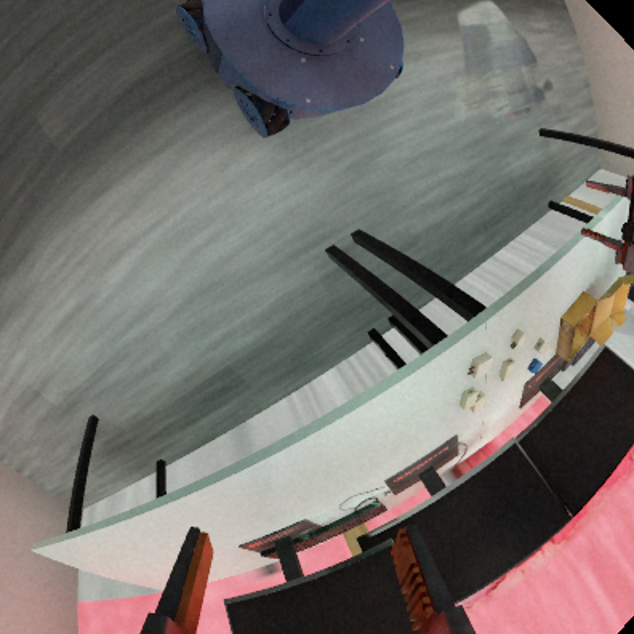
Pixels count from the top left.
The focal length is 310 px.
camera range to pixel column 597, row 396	635 millimetres.
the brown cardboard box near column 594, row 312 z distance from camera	641 millimetres.
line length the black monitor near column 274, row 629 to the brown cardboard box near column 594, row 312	1207 millimetres.
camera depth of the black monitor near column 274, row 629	454 millimetres.
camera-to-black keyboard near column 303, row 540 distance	729 millimetres.
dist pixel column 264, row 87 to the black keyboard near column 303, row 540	1220 millimetres.
